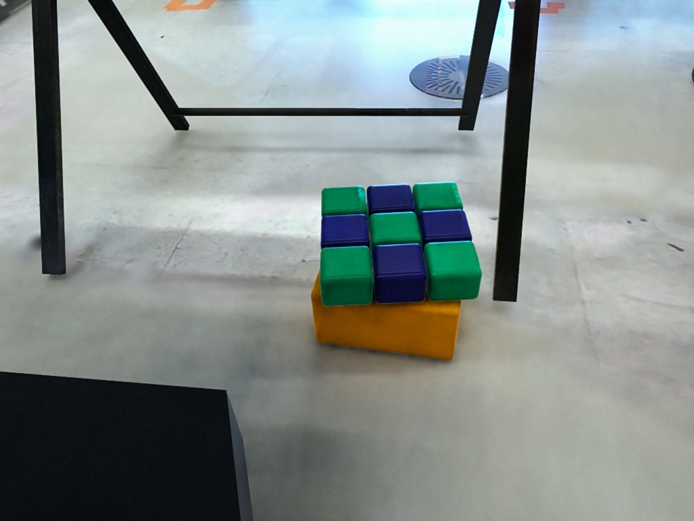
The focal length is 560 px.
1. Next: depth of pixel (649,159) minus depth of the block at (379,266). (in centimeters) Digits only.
39
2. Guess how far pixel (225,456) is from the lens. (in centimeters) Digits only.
51
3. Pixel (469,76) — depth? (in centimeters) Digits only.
95
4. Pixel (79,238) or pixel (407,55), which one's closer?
pixel (79,238)
